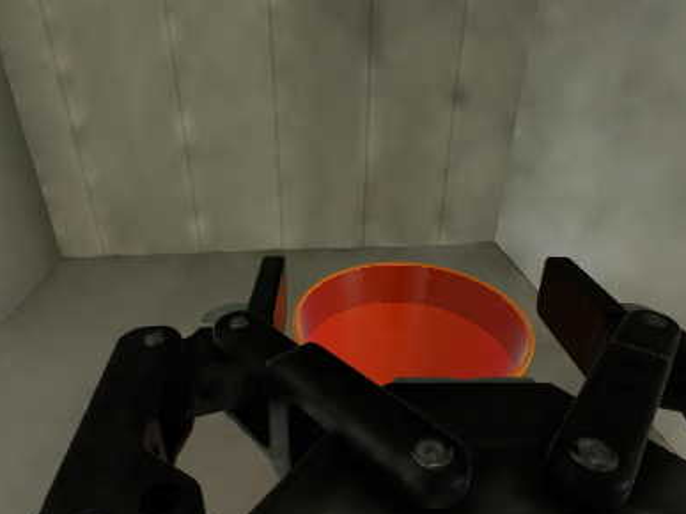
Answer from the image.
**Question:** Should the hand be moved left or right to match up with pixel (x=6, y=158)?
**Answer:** Left, that's it.

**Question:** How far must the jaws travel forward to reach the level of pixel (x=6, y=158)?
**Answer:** Approx. 15.5 cm.

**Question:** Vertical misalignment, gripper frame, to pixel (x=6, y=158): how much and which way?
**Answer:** You need 0.4 cm up.

